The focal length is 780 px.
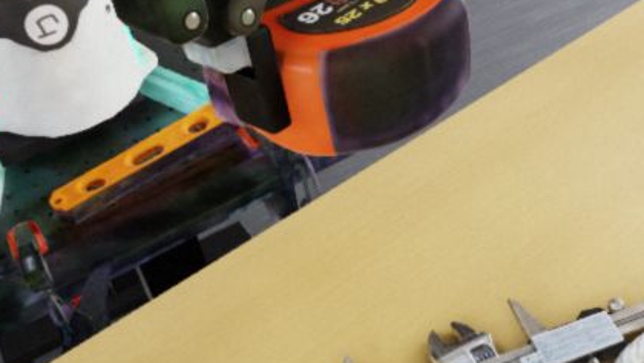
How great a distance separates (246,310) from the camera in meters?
0.577

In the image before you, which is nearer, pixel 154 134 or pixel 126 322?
pixel 126 322

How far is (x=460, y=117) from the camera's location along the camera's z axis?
0.716 metres

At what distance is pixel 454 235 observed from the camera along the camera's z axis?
1.988ft

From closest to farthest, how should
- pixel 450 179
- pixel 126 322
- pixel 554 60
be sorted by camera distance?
pixel 126 322
pixel 450 179
pixel 554 60

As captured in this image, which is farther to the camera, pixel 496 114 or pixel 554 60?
pixel 554 60

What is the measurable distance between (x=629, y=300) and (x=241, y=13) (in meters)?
0.417

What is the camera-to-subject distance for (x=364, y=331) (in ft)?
1.799

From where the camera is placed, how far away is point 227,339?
56.0 cm

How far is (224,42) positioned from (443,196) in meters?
0.435

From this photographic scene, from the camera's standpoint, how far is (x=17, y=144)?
2.471 ft

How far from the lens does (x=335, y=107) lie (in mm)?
245

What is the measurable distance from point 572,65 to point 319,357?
40.8 cm

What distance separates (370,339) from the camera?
54.3 cm

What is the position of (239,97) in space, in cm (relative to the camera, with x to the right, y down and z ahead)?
(-2.6, -2.7, 25.5)

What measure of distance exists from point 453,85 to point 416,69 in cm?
2.1

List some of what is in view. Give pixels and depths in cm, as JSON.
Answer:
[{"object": "tape measure", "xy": [339, 29], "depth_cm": 24.6}, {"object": "orange spirit level", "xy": [140, 169], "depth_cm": 72.2}, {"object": "silver calipers", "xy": [584, 336], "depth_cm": 50.1}]

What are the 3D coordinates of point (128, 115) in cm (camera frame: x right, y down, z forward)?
(-19.1, -6.6, 78.6)
